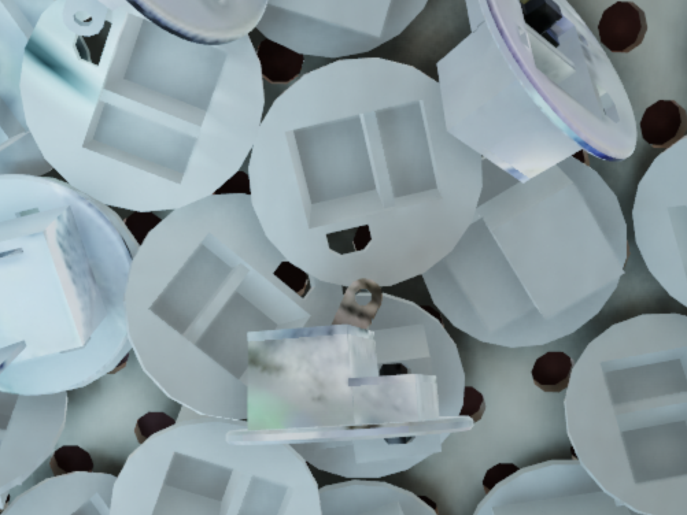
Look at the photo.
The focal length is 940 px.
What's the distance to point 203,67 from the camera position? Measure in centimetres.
Depth: 14.1cm.
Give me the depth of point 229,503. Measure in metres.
0.151m from the camera.
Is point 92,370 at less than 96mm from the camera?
No
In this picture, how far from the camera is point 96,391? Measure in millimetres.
The camera is 160mm from point 96,391.
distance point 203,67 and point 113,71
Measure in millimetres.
I get 15mm.
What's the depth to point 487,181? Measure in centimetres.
About 14.7cm from the camera.
